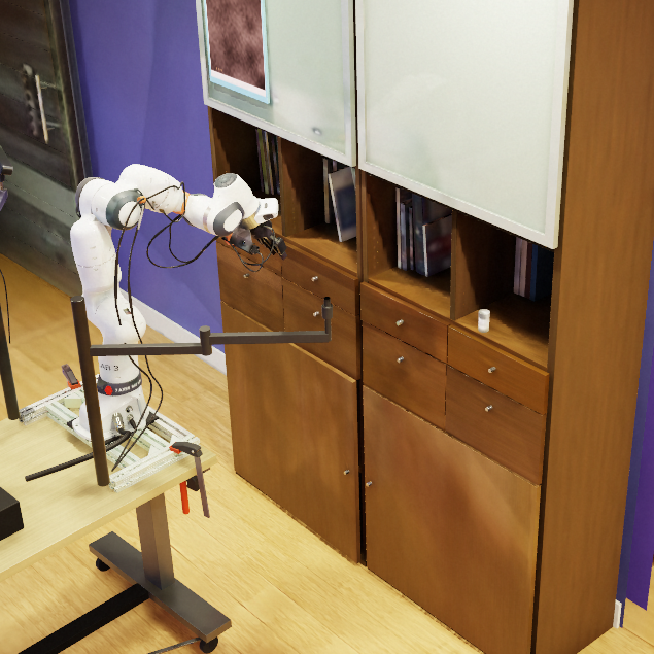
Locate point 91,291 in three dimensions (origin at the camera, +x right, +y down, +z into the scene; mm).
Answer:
(-640, -95, 3514)

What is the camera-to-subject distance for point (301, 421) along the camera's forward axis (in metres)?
4.259

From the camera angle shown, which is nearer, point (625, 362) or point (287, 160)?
point (625, 362)

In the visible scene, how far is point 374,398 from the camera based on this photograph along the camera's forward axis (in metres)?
3.897

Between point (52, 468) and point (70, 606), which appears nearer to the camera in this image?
point (52, 468)

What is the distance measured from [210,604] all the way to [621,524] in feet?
4.355

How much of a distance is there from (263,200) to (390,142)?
53.8cm

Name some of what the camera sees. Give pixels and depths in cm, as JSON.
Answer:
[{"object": "drawer", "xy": [480, 417], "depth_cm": 354.1}, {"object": "cabinet door", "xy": [479, 553], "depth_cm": 375.9}]

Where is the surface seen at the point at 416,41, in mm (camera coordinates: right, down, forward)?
(223, -711, 3227)

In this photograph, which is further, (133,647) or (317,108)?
(133,647)

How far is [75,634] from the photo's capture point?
3.913 meters

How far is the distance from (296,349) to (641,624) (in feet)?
4.514

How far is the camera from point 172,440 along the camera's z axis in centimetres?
366.3

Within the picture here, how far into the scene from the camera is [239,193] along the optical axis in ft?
12.208

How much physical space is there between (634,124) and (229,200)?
1189 mm

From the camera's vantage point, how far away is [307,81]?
11.885 feet

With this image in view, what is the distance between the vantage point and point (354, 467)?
409.2cm

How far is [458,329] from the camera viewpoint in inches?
137.89
